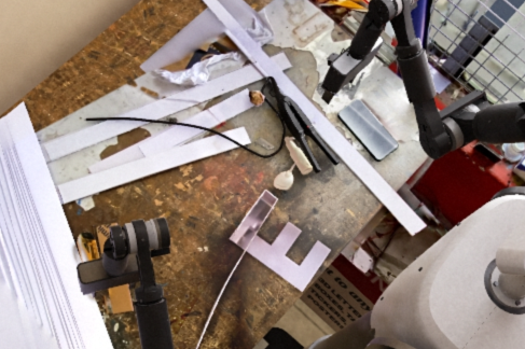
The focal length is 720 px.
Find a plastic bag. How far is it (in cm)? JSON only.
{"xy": [192, 54], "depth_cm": 182.8}
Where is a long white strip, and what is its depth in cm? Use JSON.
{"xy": [93, 180], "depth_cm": 171.1}
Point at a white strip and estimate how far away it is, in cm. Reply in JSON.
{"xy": [182, 97], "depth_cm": 180.7}
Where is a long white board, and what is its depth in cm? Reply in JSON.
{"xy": [253, 51], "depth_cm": 186.8}
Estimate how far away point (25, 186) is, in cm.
168.0
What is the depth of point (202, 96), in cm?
181.5
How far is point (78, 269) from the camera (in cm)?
141.0
